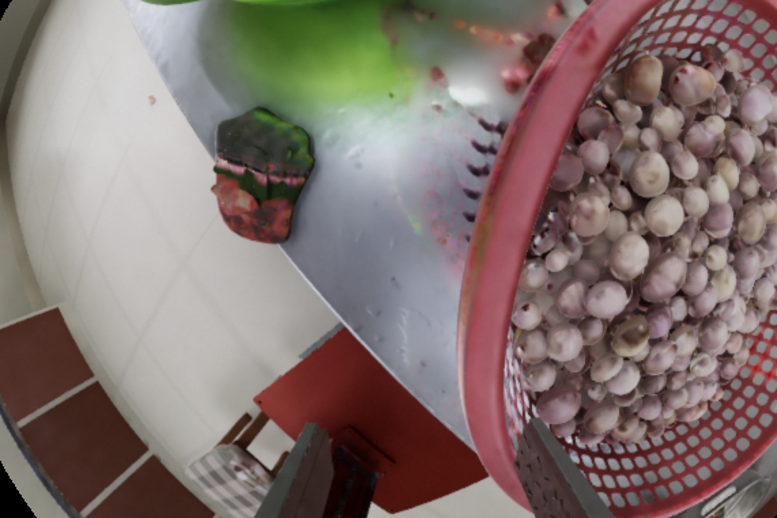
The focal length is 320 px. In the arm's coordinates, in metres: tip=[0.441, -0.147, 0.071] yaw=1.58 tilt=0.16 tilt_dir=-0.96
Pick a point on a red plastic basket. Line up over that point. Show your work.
Red plastic basket: at (542, 116)
Where the gripper would land: (441, 287)
Offset right in the image ≈ 0.033 m
Offset up in the image ≈ 0.099 m
Image right, in the arm's axes = (cos(yaw), sin(yaw)) = (cos(1.58), sin(1.58)) = (-0.009, 1.000)
Image up, in the arm's axes = (-sin(yaw), cos(yaw)) = (-1.000, -0.009)
Move = offset right × image right + offset up × image up = 0.033 × (-0.009, 1.000) + 0.099 × (-1.000, -0.009) = (-0.099, 0.032) m
New position = tip + move = (0.441, -0.147) + (-0.099, 0.032) = (0.342, -0.115) m
Distance to move = √((-0.099)² + 0.032²) = 0.104 m
Lined up already (within 0.02 m)? 0.104 ≥ 0.02, so no
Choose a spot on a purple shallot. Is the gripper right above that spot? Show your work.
Purple shallot: at (742, 144)
Where the gripper would land: (441, 287)
Offset right in the image ≈ 0.175 m
Offset up in the image ≈ 0.111 m
Image right, in the arm's axes = (cos(yaw), sin(yaw)) = (cos(1.58), sin(1.58)) = (-0.009, 1.000)
Image up, in the arm's axes = (-sin(yaw), cos(yaw)) = (-1.000, -0.009)
Move = offset right × image right + offset up × image up = 0.175 × (-0.009, 1.000) + 0.111 × (-1.000, -0.009) = (-0.113, 0.174) m
New position = tip + move = (0.441, -0.147) + (-0.113, 0.174) = (0.328, 0.027) m
Distance to move = √((-0.113)² + 0.174²) = 0.207 m
Lined up (within 0.02 m)? 0.207 ≥ 0.02, so no
